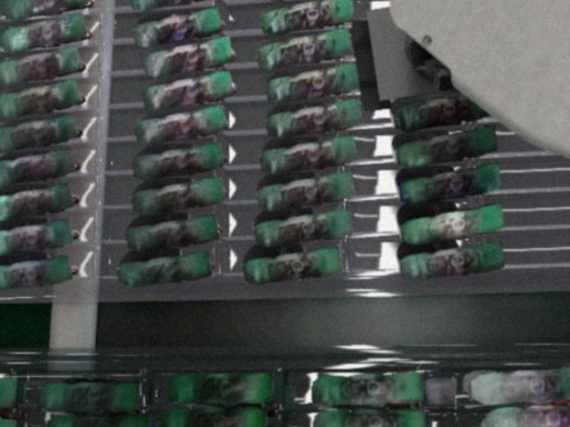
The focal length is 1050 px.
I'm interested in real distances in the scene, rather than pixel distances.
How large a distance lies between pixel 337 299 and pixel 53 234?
234 mm

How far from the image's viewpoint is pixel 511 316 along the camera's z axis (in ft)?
2.73

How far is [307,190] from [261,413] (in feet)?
0.59

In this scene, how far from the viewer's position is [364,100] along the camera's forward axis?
2.546ft

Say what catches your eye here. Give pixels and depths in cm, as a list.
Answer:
- green circuit board (204,156): 83.5 cm

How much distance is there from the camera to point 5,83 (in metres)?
0.88

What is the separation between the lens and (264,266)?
0.81m

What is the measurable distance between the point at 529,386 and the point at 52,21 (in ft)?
1.57

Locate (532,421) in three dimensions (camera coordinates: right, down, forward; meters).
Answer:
(0.164, 0.139, 0.721)

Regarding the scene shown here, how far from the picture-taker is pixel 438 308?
841mm

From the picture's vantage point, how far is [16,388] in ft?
2.50

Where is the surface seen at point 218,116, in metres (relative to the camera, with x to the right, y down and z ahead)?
(-0.053, -0.078, 0.842)

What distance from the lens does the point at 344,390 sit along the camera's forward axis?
2.416 ft

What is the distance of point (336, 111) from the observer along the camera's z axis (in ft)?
2.72

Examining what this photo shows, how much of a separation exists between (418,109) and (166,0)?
9.04 inches
